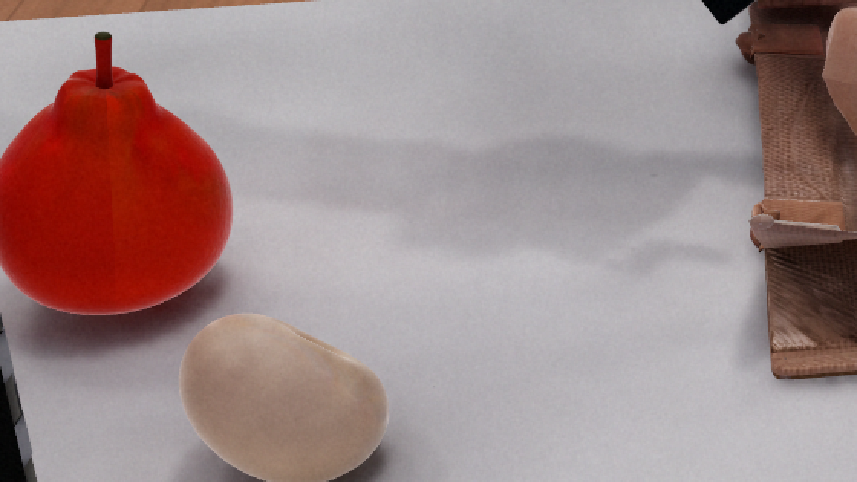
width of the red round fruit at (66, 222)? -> 80 mm
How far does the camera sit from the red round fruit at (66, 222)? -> 764 mm
